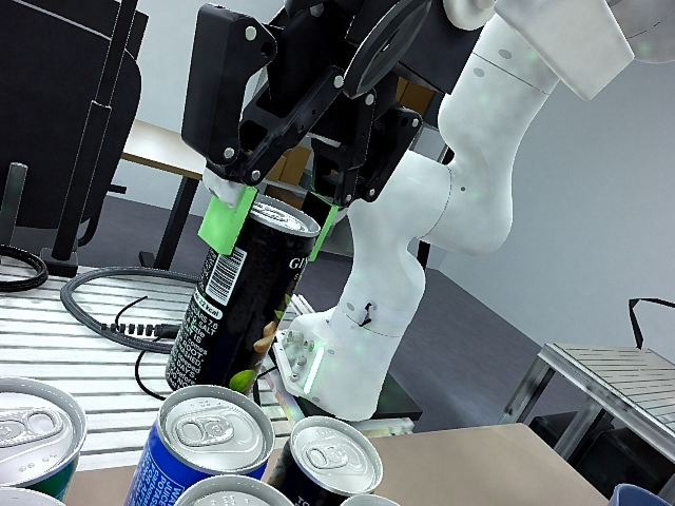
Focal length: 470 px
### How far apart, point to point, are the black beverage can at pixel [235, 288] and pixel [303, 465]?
~9.1 cm

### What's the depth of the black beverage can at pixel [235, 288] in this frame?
~23.8 cm

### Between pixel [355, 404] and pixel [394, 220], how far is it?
~28.4 cm

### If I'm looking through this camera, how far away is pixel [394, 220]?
~60.7 cm

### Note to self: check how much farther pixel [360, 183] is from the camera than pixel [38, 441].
~11.2 cm

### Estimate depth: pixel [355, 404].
~69.5 cm

